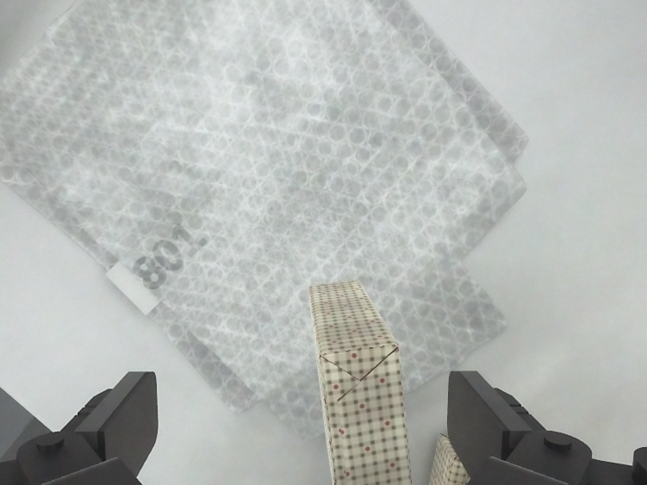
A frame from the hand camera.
The depth gap between the beige plaid box at pixel <371, 358> and the farther spot at pixel <13, 34> is 90 mm.
Of the spot at pixel <77, 375> and the spot at pixel <382, 433>, the one sitting further away is the spot at pixel <77, 375>.
Taking depth into account, the beige plaid box at pixel <371, 358> and the spot at pixel <621, 233> are 201 mm apart.
The direct distance between the spot at pixel <13, 34> and the spot at pixel <457, 34> works out to 258 mm.
The spot at pixel <604, 67> lies at roughly 287 mm from the camera.
From the viewpoint of this photo, the spot at pixel <457, 34> is 282 mm away.
The distance between the lens and the spot at pixel <621, 233> is 297 mm.
The straight-line distance between the spot at pixel <430, 436> and the spot at pixel <604, 67> is 242 mm.
